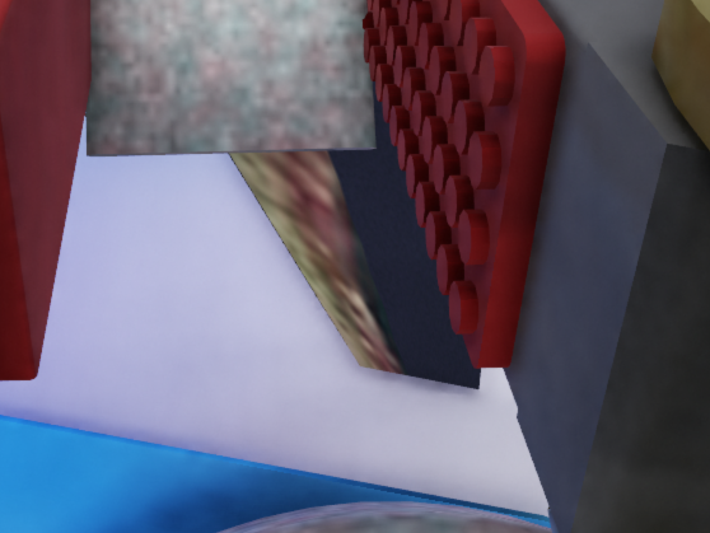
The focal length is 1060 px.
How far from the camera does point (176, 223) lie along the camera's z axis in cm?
17.8

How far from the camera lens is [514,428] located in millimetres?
182

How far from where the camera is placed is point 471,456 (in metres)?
0.180

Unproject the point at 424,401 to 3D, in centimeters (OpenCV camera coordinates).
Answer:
(1.1, 2.2, 18.0)

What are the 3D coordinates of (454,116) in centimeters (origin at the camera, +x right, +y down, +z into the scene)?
(0.6, -0.9, 6.4)

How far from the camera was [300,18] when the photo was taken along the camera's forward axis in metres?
0.097

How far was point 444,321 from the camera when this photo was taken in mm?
180

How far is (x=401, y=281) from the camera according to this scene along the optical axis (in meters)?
0.180

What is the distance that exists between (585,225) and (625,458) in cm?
1.1

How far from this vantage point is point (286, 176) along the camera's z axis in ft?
0.590

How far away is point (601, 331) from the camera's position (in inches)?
1.97

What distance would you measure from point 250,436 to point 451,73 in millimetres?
120

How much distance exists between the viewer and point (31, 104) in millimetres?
60

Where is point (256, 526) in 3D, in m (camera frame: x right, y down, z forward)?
(-0.015, 0.039, 0.162)

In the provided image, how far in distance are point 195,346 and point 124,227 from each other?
24 mm

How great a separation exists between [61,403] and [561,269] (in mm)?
133

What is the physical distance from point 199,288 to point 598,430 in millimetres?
132

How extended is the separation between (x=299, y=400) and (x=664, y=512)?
0.416 feet
